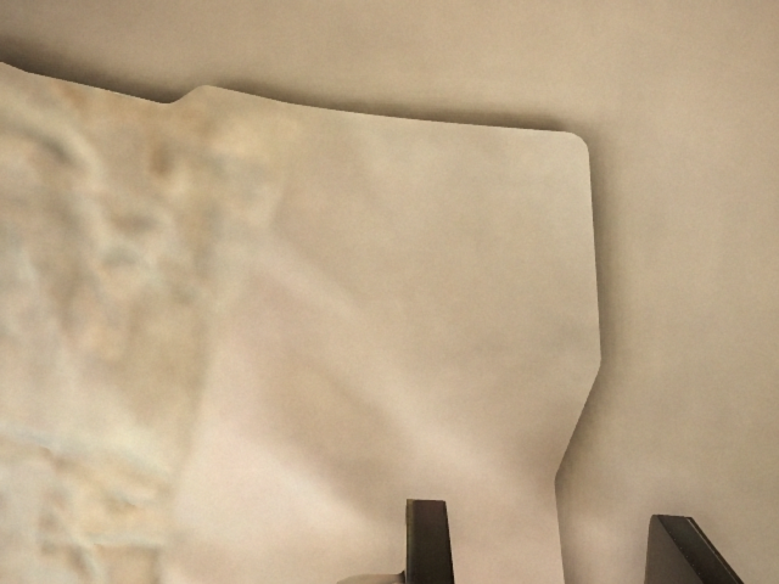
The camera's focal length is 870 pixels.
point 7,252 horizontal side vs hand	left
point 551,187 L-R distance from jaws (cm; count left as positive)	-0.2
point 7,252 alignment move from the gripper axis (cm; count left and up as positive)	[10.5, 5.7]
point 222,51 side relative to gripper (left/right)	left
